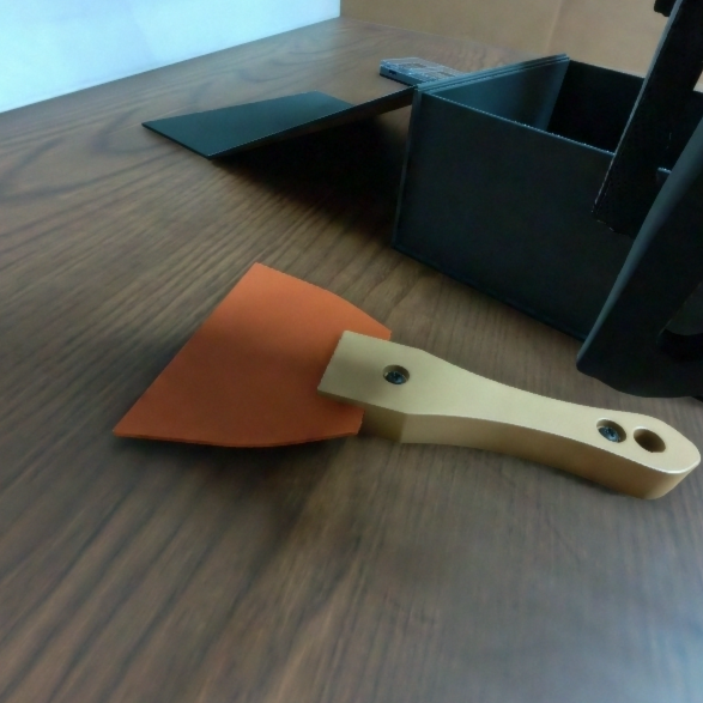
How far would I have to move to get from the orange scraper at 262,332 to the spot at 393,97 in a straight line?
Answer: 13.1cm
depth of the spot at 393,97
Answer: 21.9cm
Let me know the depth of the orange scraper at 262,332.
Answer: 17.9cm
